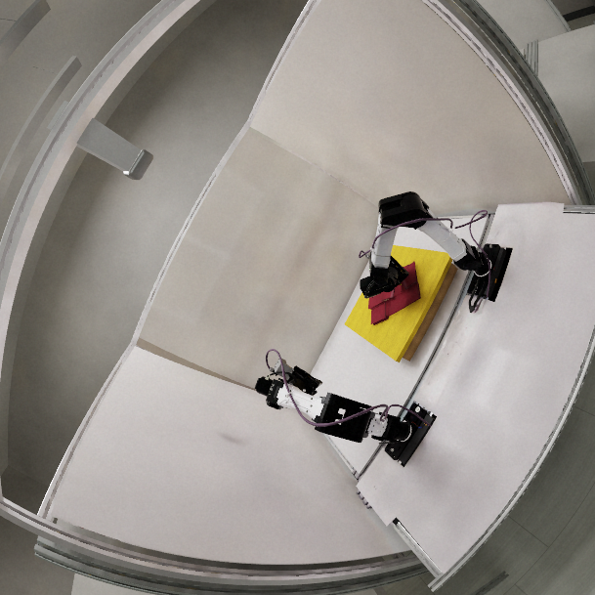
<question>What's the length of the vector from the yellow rectangular slab at (403, 337) to the surface at (316, 230)? Answer in centimeters.</question>
<answer>75.1 cm</answer>
<question>Quick one: depth of the yellow rectangular slab at (403, 337)? Answer in centimeters.</question>
<answer>99.8 cm</answer>
<question>How far apart, point to point, are the surface at (279, 117) and the surface at (461, 518)? Answer in centimeters.</question>
<answer>158.2 cm</answer>
